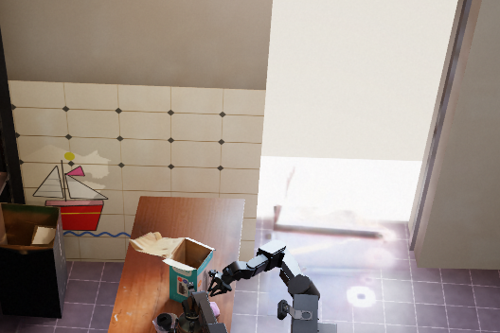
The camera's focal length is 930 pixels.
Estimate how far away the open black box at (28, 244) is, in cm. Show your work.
Physical size ≈ 69.2 cm
Endpoints: (23, 315), (31, 205)
Apparent size = √((31 - 23)² + (315 - 205)²) = 110 px
Depth = focal length · physical size / apparent size = 930 · 69.2 / 110 = 585.1 cm
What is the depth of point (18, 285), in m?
5.583
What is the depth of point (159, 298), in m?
4.603
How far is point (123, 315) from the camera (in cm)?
450.0
